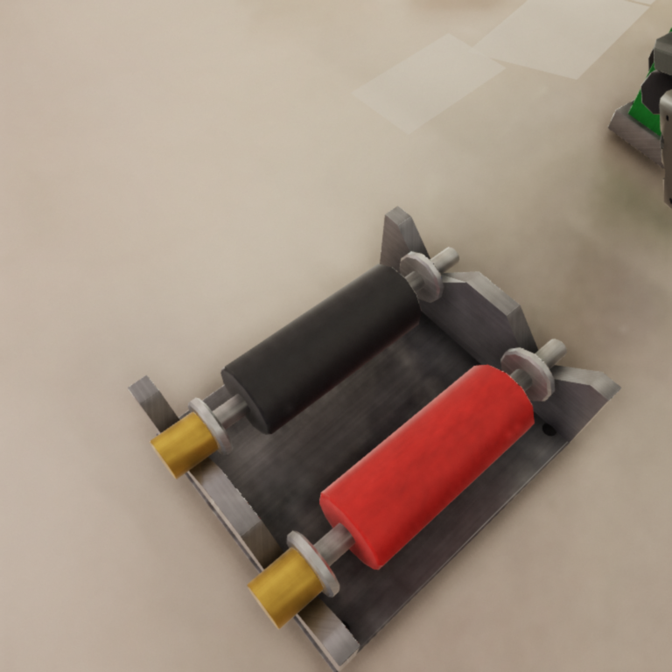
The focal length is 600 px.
Estimate how far from the lens the black roller at <259, 380> is. Report lengths in m. Leave out the unit.
=> 0.182
Find the difference in distance from the camera, the spot at pixel <265, 167> versus the red roller at <415, 465>. Report lengths in m. Leave out the unit.
=> 0.127
I need the actual distance from the black roller at <259, 380> to the spot at pixel <250, 598>, not the on-screen one. Report lengths in m. Leave out the unit.
=> 0.073
Check whether the spot at pixel <279, 28> lies at a greater depth than the spot at pixel <476, 275>. Reply YES or NO.
=> YES
Which is at less depth: the spot at pixel <547, 537> or the spot at pixel <37, 206>?
=> spot at pixel <547, 537>
Tell me the distance between the camera and the spot at pixel <619, 302>. Report lengths in m. Leave out the unit.
=> 0.255
Measure how far the red roller at <415, 465> and the spot at pixel <619, 302> are from each other. Report lengths in m. Leave out the unit.
=> 0.140
What depth would a depth sensor at the camera report for the spot at pixel <250, 598> (m)? Leave out the unit.
=> 0.195
